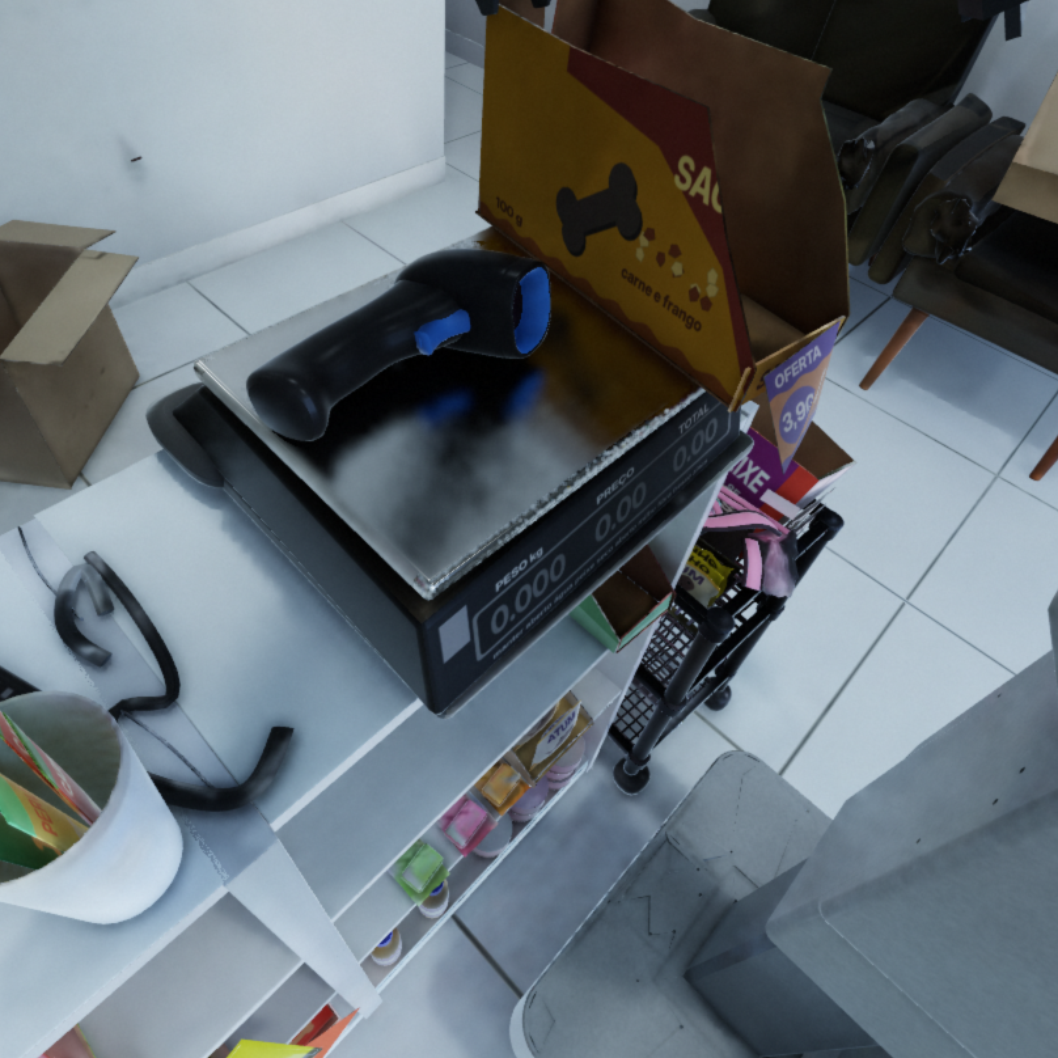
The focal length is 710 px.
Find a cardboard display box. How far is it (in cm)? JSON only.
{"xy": [729, 152], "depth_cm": 47.7}
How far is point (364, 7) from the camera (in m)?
2.03
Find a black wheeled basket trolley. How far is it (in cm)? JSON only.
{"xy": [661, 722], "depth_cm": 106.2}
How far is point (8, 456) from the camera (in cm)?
153.0
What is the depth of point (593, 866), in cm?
119.2
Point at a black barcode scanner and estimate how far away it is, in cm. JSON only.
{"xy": [428, 312], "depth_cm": 40.9}
